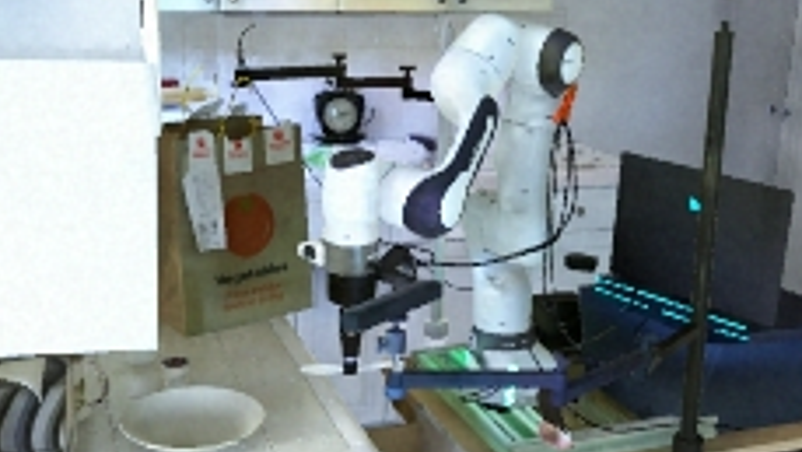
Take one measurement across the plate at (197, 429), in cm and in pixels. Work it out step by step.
Actual size ≈ 21.9 cm
Edge pixels: (119, 418), (265, 418)
Size in pixels = 265 - 119 = 146 px
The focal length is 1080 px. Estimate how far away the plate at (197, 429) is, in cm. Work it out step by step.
Distance = focal length · actual size / size in pixels = 1080 · 21.9 / 146 = 162.0 cm
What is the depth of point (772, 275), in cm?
194.4
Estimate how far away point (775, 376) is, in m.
2.043
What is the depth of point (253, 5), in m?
3.381
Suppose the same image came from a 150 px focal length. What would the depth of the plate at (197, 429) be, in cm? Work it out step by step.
Distance = focal length · actual size / size in pixels = 150 · 21.9 / 146 = 22.5 cm
